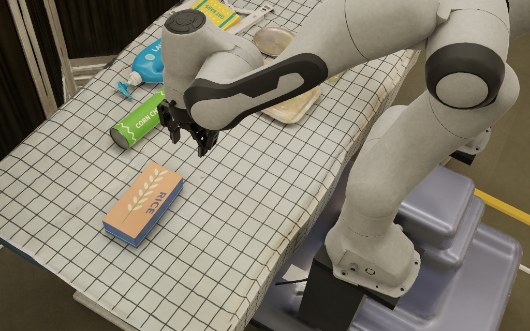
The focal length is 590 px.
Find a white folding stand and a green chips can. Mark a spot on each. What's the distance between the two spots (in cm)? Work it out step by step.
White folding stand: pixel (244, 26), depth ≈ 183.6 cm
Green chips can: pixel (123, 129), depth ≈ 147.9 cm
Offset across the image ≈ 45.2 cm
Depth offset = 183.6 − 147.9 = 35.7 cm
Straight-line distance = √(offset across the image² + depth offset²) = √(45.2² + 35.7²) = 57.6 cm
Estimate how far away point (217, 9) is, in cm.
184.9
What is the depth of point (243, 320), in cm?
132.4
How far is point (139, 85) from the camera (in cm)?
166.9
